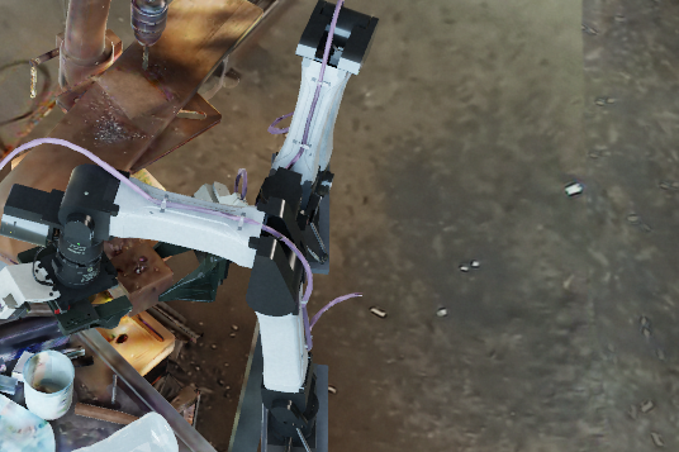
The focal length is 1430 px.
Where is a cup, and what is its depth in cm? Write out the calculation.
Position in the image: (50, 384)
Edge pixels: (24, 385), (73, 385)
Span in pixels = 73 - 24 = 49 px
Real span ~ 6.7 cm
Depth = focal length * real span / span in pixels = 1430 * 6.7 / 49 = 195.5 cm
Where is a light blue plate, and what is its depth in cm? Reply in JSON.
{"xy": [15, 431], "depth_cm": 203.2}
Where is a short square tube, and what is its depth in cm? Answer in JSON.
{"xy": [10, 385], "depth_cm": 205.2}
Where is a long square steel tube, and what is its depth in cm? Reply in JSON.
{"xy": [10, 328], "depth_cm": 209.8}
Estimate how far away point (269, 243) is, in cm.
169.9
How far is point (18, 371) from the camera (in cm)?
206.4
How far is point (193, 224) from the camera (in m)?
1.707
